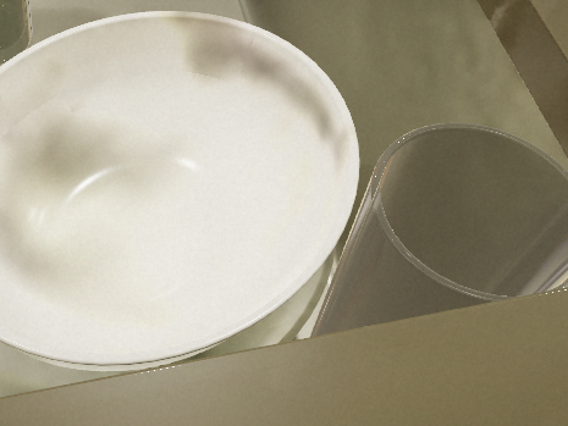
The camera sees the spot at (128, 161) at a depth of 30.7 centimeters.
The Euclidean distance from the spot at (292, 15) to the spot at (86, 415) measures 35.1 centimeters.
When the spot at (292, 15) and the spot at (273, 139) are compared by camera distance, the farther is the spot at (292, 15).
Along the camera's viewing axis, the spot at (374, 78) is 32.8 centimeters out.
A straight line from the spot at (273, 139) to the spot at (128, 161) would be 6.9 centimeters long.
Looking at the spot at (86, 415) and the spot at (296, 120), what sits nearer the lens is the spot at (86, 415).
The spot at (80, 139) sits 30.0 centimeters from the camera.
